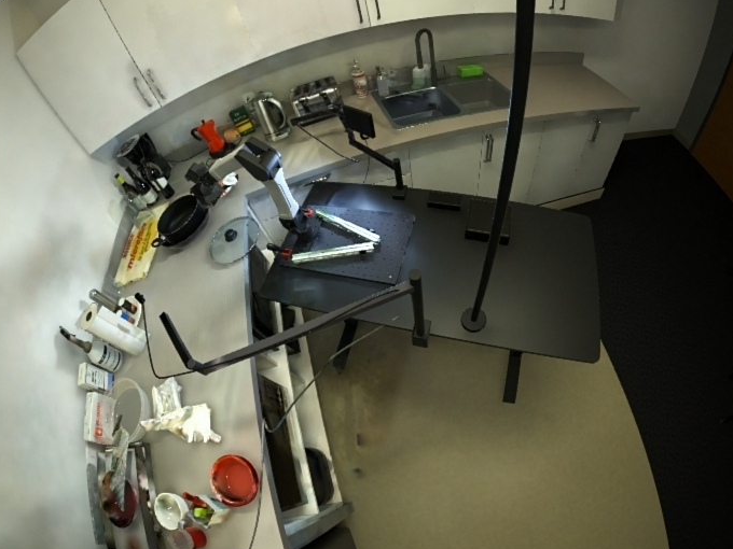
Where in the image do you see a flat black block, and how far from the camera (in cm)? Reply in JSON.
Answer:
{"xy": [446, 200], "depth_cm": 118.3}

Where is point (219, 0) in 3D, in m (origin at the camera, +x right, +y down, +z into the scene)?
(-0.618, -1.160, 0.915)

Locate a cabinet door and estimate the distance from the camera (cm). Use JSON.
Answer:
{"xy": [157, 26], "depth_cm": 90.0}

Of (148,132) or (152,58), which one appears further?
(148,132)

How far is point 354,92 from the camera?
1.766m

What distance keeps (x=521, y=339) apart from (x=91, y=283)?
179.9 cm

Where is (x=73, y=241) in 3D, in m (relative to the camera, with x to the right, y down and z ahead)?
(-1.368, -0.170, 1.071)

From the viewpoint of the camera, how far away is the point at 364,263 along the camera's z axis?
1122mm

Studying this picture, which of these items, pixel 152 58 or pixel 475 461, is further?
pixel 475 461

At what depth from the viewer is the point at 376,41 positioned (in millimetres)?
1528

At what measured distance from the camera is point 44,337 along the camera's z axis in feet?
2.597

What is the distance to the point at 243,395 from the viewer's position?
93.4cm

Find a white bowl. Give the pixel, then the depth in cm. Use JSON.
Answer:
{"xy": [170, 508], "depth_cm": 73.4}

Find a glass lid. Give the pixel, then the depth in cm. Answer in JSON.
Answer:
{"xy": [236, 236], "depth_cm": 126.1}

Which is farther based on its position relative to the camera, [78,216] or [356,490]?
[356,490]

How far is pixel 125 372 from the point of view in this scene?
105.4 centimetres

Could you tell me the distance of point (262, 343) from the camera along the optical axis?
0.677 metres

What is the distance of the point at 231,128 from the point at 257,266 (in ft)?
3.129

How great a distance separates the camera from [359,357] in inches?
74.47

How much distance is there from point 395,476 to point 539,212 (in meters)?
1.472

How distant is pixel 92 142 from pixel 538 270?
7.129 feet
